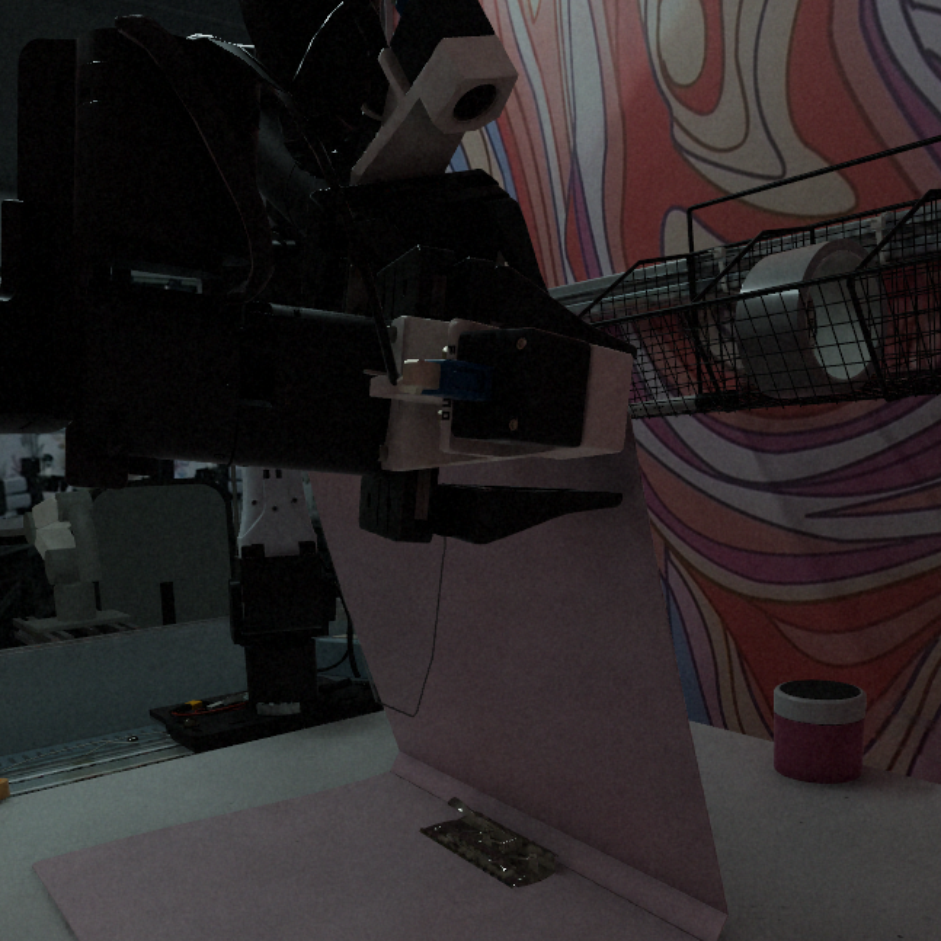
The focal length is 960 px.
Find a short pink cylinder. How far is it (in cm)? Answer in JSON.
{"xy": [812, 709], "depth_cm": 64.4}
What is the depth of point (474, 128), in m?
0.410
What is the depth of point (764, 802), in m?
0.625
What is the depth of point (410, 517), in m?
0.335
